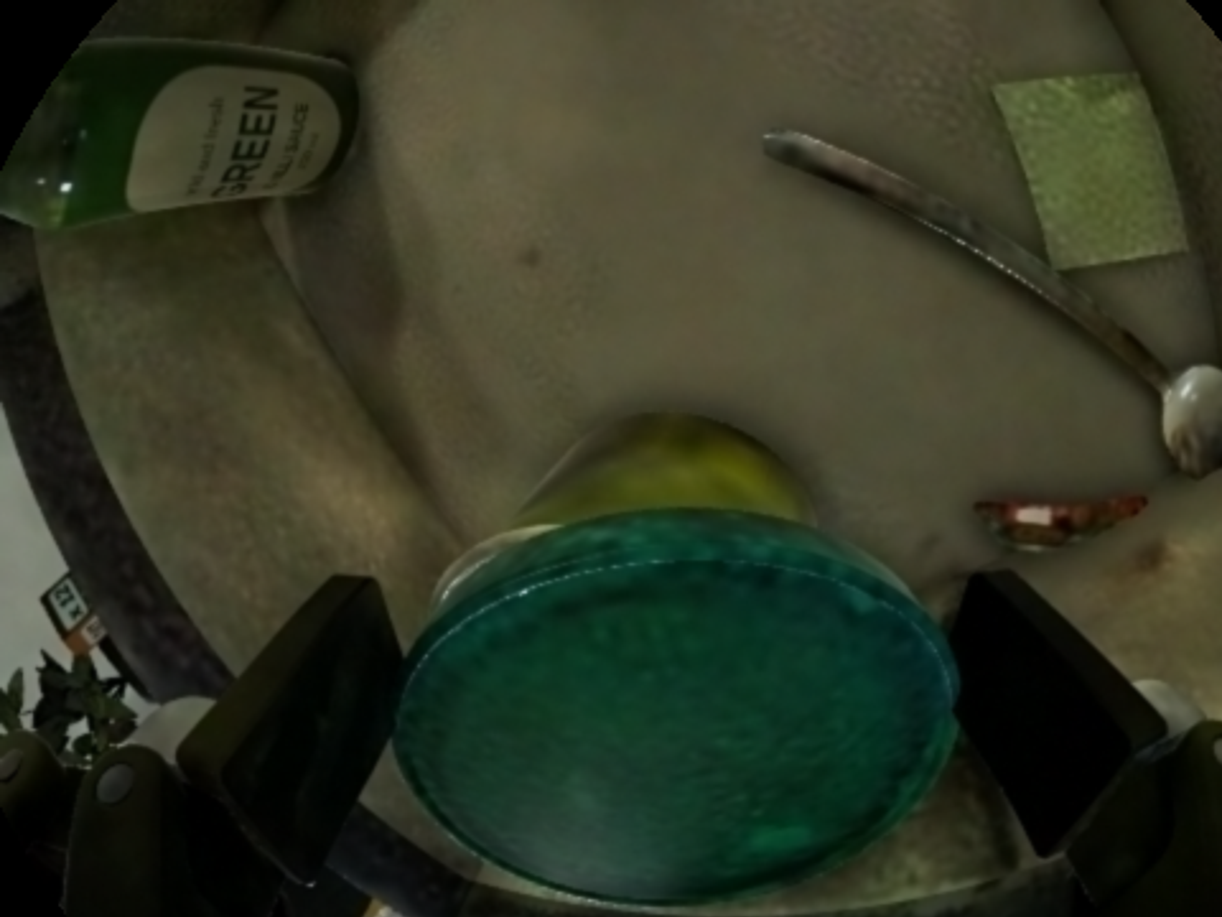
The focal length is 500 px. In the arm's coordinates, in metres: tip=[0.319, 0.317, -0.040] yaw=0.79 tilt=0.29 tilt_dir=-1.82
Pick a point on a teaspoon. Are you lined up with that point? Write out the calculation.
Teaspoon: at (1200, 416)
Where the gripper would land: (686, 582)
Error right in the picture ≈ 0.147 m
Error up in the picture ≈ 0.030 m
Picture right, in the arm's axes = (cos(yaw), sin(yaw)) = (cos(0.79), sin(0.79)) = (0.704, 0.710)
Picture up, in the arm's axes = (-sin(yaw), cos(yaw)) = (-0.710, 0.704)
Move = error right · picture right + error up · picture up = 0.147 · (0.704, 0.710) + 0.030 · (-0.710, 0.704) = (0.082, 0.125) m
New position = tip + move = (0.319, 0.317) + (0.082, 0.125) = (0.401, 0.442) m
Length of the move = √(0.082² + 0.125²) = 0.149 m
Lined up (within 0.02 m)? 0.149 ≥ 0.02, so no
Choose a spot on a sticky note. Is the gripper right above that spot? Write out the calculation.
Sticky note: at (1085, 217)
Where the gripper would land: (686, 582)
Error right in the picture ≈ 0.087 m
Error up in the picture ≈ 0.072 m
Picture right, in the arm's axes = (cos(yaw), sin(yaw)) = (cos(0.79), sin(0.79)) = (0.704, 0.710)
Picture up, in the arm's axes = (-sin(yaw), cos(yaw)) = (-0.710, 0.704)
Move = error right · picture right + error up · picture up = 0.087 · (0.704, 0.710) + 0.072 · (-0.710, 0.704) = (0.010, 0.112) m
New position = tip + move = (0.319, 0.317) + (0.010, 0.112) = (0.329, 0.429) m
Length of the move = √(0.010² + 0.112²) = 0.112 m
Lined up (within 0.02 m)? 0.112 ≥ 0.02, so no
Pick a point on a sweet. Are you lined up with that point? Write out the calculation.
Sweet: at (1034, 526)
Where the gripper would land: (686, 582)
Error right in the picture ≈ 0.090 m
Error up in the picture ≈ -0.011 m, ignoring height (the point only appears above the landing spot because of the viewpoint)
Picture right, in the arm's axes = (cos(yaw), sin(yaw)) = (cos(0.79), sin(0.79)) = (0.704, 0.710)
Picture up, in the arm's axes = (-sin(yaw), cos(yaw)) = (-0.710, 0.704)
Move = error right · picture right + error up · picture up = 0.090 · (0.704, 0.710) + (-0.011) · (-0.710, 0.704) = (0.071, 0.056) m
New position = tip + move = (0.319, 0.317) + (0.071, 0.056) = (0.390, 0.373) m
Length of the move = √(0.071² + 0.056²) = 0.090 m
Lined up (within 0.02 m)? 0.090 ≥ 0.02, so no
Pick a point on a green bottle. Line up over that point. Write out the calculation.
Green bottle: at (271, 100)
Where the gripper would land: (686, 582)
Error right in the picture ≈ -0.113 m
Error up in the picture ≈ 0.103 m
Picture right, in the arm's axes = (cos(yaw), sin(yaw)) = (cos(0.79), sin(0.79)) = (0.704, 0.710)
Picture up, in the arm's axes = (-sin(yaw), cos(yaw)) = (-0.710, 0.704)
Move = error right · picture right + error up · picture up = -0.113 · (0.704, 0.710) + 0.103 · (-0.710, 0.704) = (-0.153, -0.008) m
New position = tip + move = (0.319, 0.317) + (-0.153, -0.008) = (0.166, 0.309) m
Length of the move = √((-0.153)² + (-0.008)²) = 0.153 m
Lined up to begin with (within 0.02 m)? 0.153 ≥ 0.02, so no
